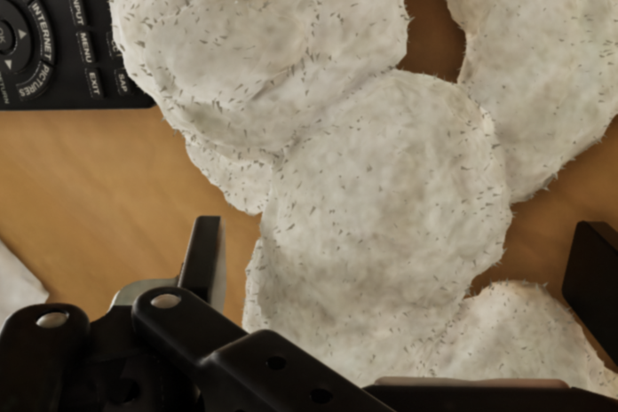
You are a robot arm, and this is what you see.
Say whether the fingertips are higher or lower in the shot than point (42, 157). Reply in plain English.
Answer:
The fingertips are lower in the shot.
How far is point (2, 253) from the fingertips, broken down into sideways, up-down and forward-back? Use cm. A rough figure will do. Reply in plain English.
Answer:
The move is 15 cm left, 5 cm down and 9 cm forward.
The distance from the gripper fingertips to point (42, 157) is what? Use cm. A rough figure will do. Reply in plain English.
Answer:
It's 15 cm.
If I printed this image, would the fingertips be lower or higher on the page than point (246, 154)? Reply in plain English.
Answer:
The fingertips are lower in the image.
